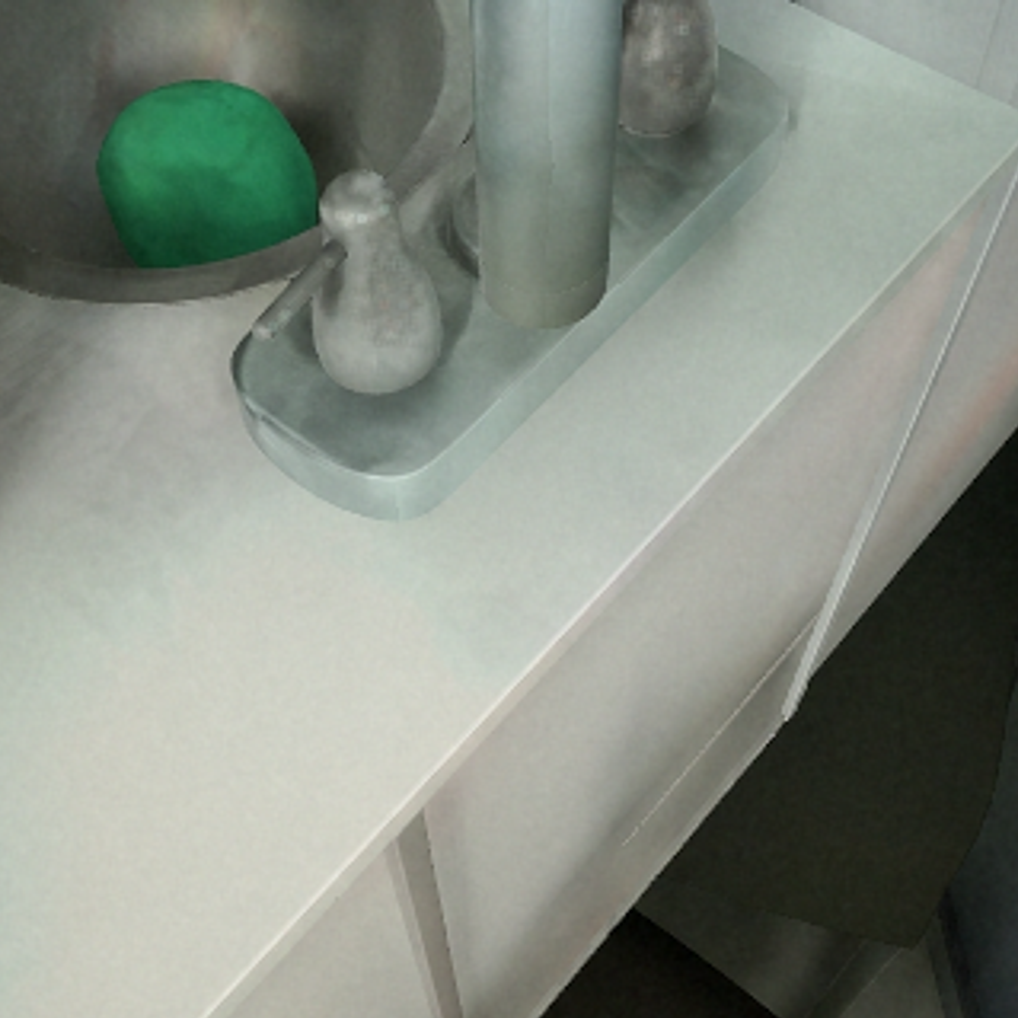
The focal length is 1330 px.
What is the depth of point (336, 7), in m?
0.411
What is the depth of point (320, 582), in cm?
28.7
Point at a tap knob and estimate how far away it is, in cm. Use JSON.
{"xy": [387, 291], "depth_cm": 26.4}
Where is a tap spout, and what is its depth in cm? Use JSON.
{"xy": [563, 84], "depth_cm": 16.7}
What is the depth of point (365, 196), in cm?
25.0
